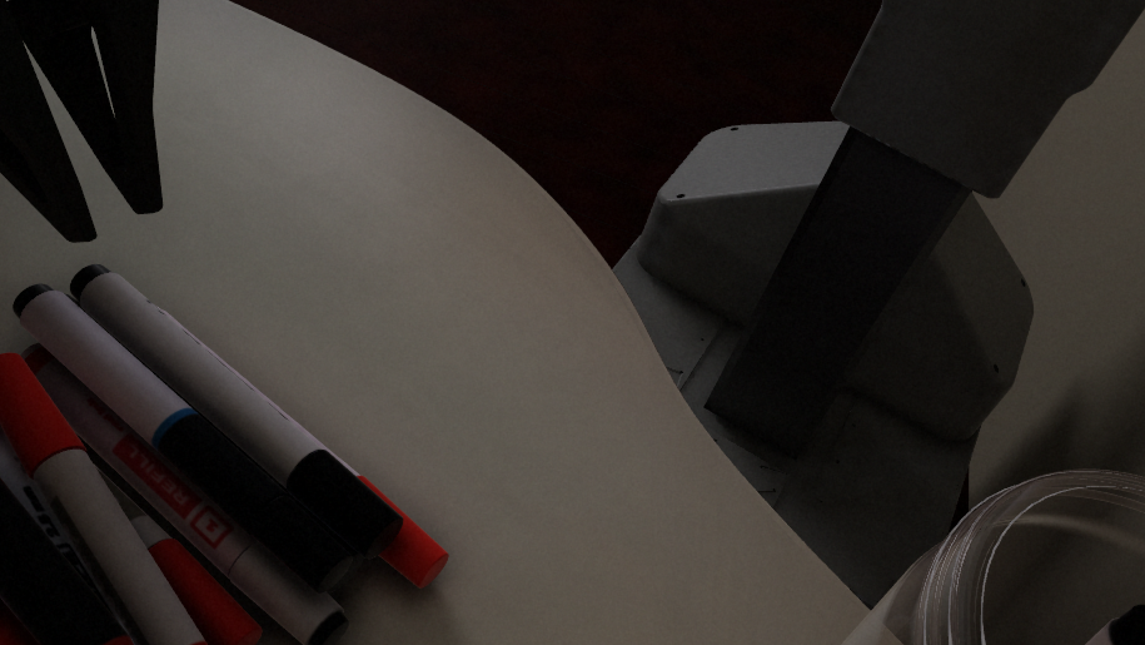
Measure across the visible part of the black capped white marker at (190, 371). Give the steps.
True span ≈ 1.6 cm
Edges: (175, 389), (208, 350)
Span in the image = √((208 − 175)² + (389 − 350)²) = 51 px
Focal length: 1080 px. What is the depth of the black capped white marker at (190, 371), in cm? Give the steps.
Depth = focal length × true span / span in the image = 1080 × 1.6 / 51 = 33.9 cm
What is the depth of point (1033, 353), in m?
1.588
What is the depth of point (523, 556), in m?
0.358
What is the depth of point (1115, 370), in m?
1.322
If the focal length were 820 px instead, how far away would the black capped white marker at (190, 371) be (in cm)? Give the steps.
Depth = focal length × true span / span in the image = 820 × 1.6 / 51 = 25.7 cm
